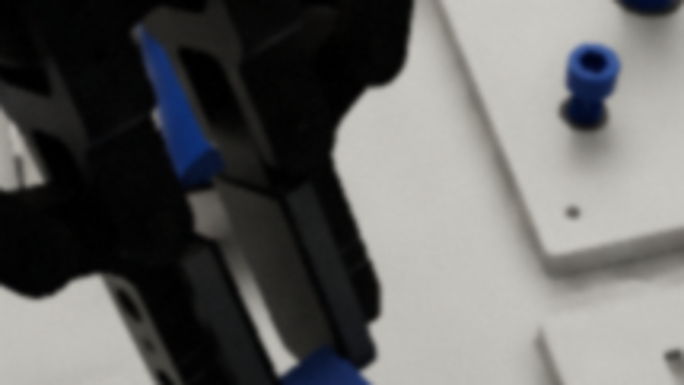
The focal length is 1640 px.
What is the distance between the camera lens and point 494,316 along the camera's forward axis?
1.255ft

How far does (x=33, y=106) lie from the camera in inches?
9.87

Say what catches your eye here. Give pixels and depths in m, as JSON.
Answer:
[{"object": "small blue fastener", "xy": [596, 84], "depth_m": 0.392}]

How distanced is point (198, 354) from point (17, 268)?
0.124 ft

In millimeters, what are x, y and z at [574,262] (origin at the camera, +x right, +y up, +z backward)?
(55, -17, -387)

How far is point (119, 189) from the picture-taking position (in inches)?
9.73

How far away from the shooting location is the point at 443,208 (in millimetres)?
402

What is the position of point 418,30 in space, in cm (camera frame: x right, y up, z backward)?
(2.0, 4.3, -43.8)

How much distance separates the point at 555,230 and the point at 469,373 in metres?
0.041

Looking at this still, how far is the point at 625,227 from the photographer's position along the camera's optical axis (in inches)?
15.28

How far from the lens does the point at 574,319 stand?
37.2 cm

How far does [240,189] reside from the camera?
0.900 feet

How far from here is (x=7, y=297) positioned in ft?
1.266
